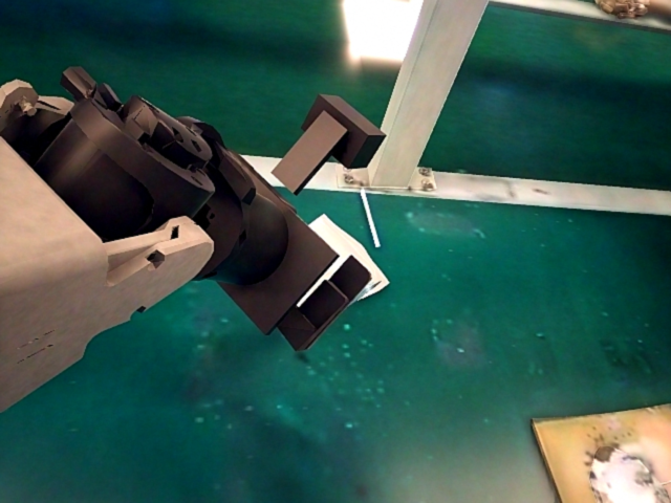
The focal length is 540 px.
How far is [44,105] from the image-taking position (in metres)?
0.213

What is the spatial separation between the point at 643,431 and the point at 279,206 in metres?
0.353

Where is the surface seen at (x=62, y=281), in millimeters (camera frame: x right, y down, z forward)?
(-76, 8, 150)

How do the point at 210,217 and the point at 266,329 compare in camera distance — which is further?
the point at 266,329

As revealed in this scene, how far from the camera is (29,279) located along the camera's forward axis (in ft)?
0.460

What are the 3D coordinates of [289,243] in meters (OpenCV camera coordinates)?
(-0.027, -0.005, 0.325)

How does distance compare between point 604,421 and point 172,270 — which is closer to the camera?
point 172,270

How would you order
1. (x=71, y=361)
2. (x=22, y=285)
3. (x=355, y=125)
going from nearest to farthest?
(x=22, y=285) → (x=71, y=361) → (x=355, y=125)

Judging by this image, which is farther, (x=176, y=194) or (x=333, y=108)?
(x=333, y=108)

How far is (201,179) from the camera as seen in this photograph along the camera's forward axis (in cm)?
22.4

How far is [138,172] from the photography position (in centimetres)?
19.2

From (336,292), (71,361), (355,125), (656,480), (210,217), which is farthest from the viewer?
(656,480)

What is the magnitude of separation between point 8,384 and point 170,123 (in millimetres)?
107

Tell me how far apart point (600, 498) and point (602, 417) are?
67 mm

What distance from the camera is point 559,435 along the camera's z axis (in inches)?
16.67

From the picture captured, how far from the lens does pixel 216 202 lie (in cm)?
26.8

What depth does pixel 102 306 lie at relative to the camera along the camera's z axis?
17.9cm

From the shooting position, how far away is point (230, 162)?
262mm

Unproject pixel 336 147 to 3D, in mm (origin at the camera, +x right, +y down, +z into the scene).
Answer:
(0, -60, 312)

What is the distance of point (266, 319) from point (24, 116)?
0.548ft

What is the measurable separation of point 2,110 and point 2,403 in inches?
3.96

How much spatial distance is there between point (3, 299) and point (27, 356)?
0.037 m

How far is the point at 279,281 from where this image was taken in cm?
32.3
